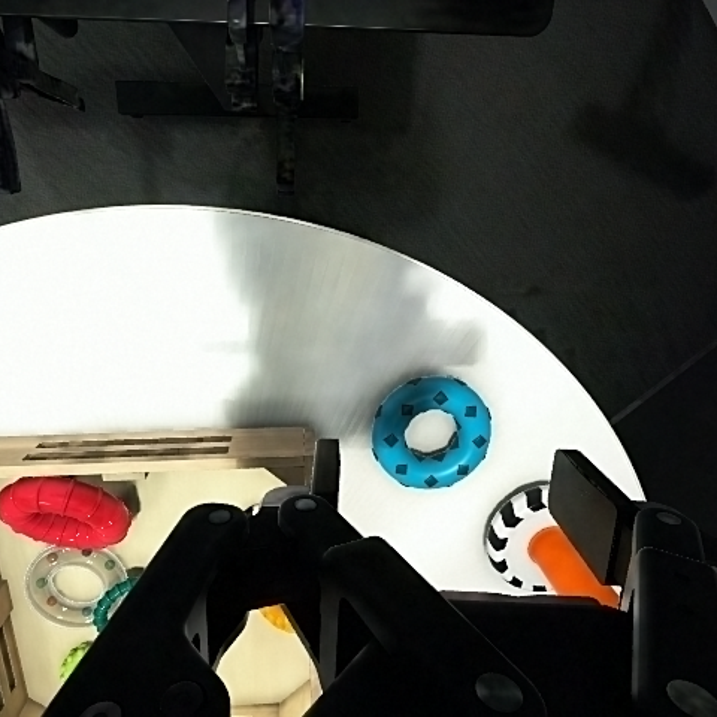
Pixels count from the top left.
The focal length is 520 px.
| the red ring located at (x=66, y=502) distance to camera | 36 cm |
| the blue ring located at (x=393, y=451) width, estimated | 9 cm |
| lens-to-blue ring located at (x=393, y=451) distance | 41 cm |
